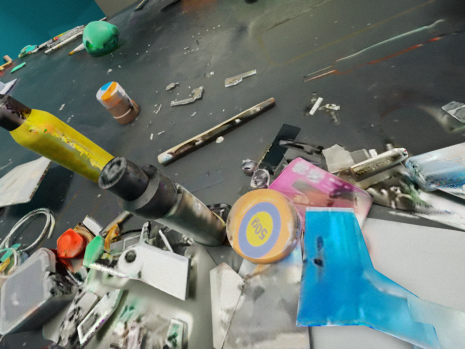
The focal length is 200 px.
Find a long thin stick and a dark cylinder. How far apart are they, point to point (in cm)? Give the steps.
Long thin stick: at (203, 136), depth ≈ 19.9 cm
Dark cylinder: at (134, 190), depth ≈ 7.8 cm
Offset across the image ≈ 4.4 cm
Depth offset = 19.9 - 7.8 = 12.1 cm
Distance = √(offset across the image² + depth offset²) = √(4.4² + 12.1²) = 12.9 cm
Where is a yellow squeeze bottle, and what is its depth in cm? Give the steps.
Location: (47, 141)
Edges: (51, 160), (72, 128)
Apparent size = √((72 - 51)² + (160 - 128)²) = 38 px
Physical size ≈ 3.5 cm
Depth = focal length · physical size / apparent size = 200 · 3.5 / 38 = 18.4 cm
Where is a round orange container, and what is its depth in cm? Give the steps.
Location: (266, 211)
Edges: (237, 253), (290, 199)
Apparent size = √((290 - 237)² + (253 - 199)²) = 76 px
Physical size ≈ 4.5 cm
Depth = focal length · physical size / apparent size = 200 · 4.5 / 76 = 11.8 cm
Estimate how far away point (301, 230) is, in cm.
12.2
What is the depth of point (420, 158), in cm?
12.4
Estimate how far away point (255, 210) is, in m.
0.13
